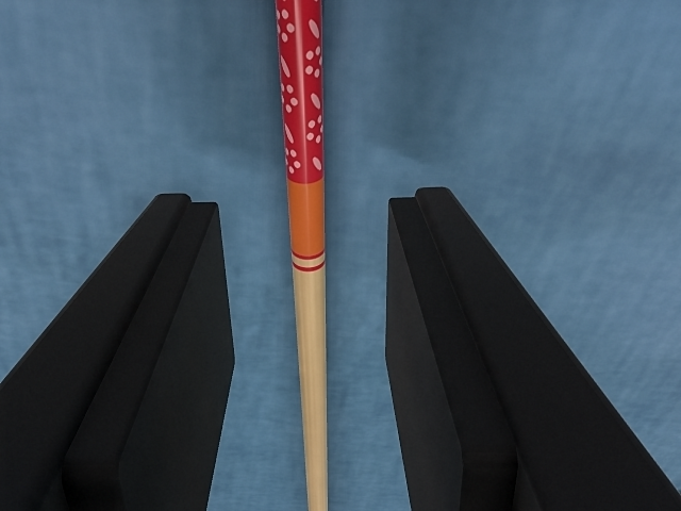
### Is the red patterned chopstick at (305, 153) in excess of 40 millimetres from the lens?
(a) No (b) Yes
(b) Yes

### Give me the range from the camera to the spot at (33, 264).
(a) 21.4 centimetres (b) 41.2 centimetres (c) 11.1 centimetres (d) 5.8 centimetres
(c) 11.1 centimetres

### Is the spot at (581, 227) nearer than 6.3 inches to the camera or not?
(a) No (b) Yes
(b) Yes

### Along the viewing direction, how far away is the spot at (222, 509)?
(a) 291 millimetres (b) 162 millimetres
(b) 162 millimetres

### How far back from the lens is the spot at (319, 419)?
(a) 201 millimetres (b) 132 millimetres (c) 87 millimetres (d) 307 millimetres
(b) 132 millimetres

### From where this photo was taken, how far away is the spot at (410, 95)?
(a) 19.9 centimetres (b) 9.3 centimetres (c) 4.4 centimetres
(b) 9.3 centimetres

